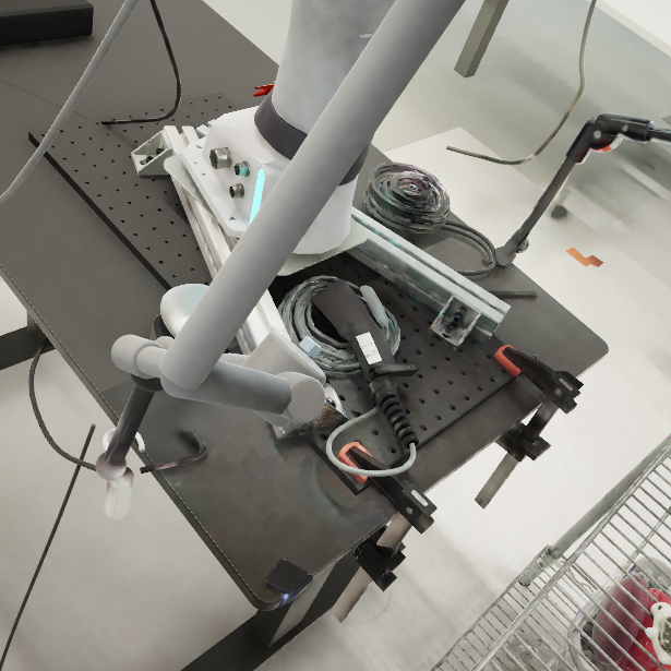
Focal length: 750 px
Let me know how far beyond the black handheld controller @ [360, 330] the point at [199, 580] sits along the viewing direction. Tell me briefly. Depth difference is 0.6 m.
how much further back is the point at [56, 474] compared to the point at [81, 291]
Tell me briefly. Roughly 0.7 m.
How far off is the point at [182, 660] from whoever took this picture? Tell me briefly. Looks like 1.3 m.
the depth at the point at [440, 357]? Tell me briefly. The point at [440, 357] sits about 0.9 m away.
